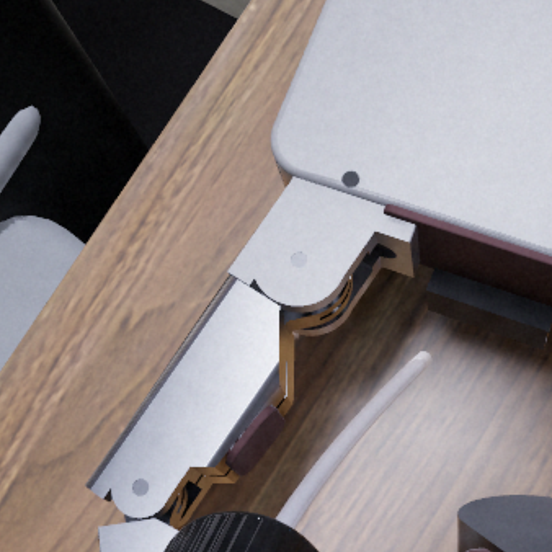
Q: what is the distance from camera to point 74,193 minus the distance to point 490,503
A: About 665 mm
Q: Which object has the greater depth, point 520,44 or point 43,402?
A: Point 43,402
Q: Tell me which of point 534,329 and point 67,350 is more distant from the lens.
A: Point 67,350
